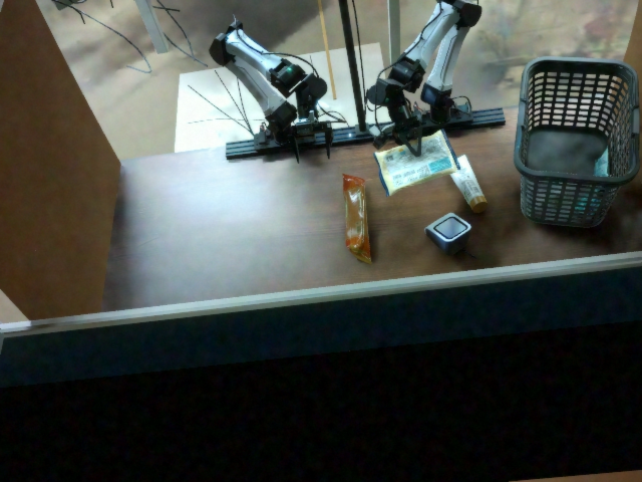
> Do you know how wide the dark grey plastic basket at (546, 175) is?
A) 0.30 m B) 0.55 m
A
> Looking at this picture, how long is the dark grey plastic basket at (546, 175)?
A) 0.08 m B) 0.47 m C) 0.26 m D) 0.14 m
B
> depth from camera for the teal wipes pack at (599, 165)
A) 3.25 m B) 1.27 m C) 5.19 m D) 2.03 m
D
